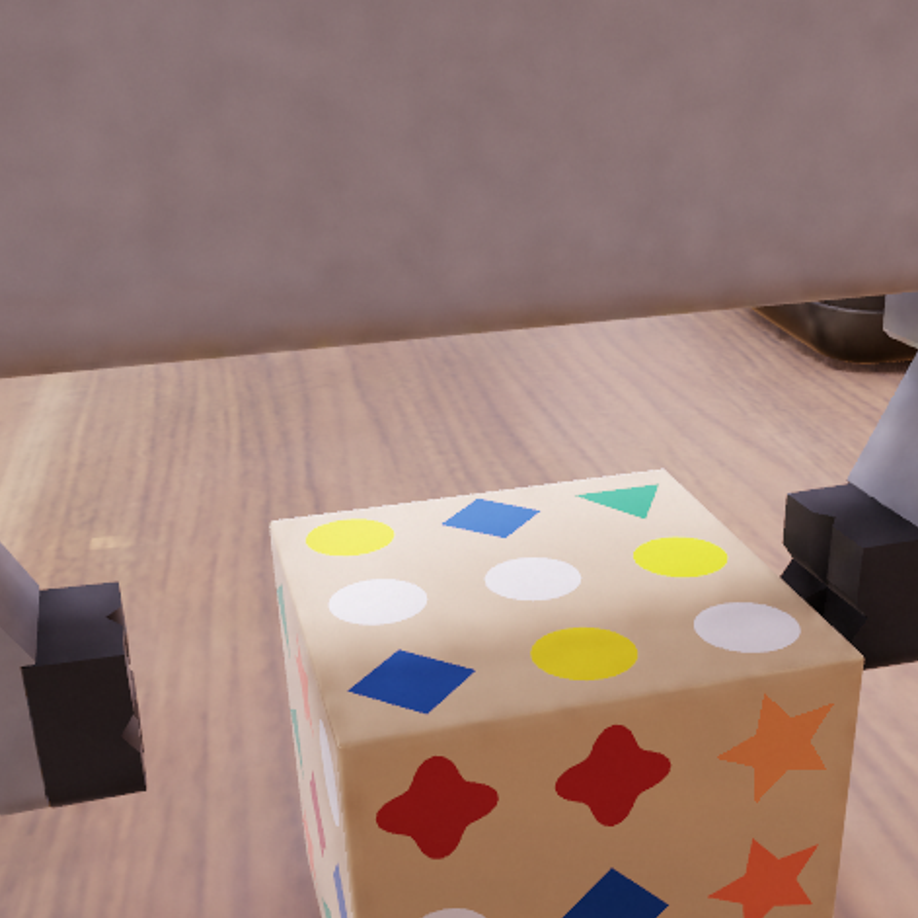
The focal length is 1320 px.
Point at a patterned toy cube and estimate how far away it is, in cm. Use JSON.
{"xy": [484, 751], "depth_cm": 13.1}
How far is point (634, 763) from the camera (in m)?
0.136
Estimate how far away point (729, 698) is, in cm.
13.6
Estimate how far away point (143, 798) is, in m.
0.216
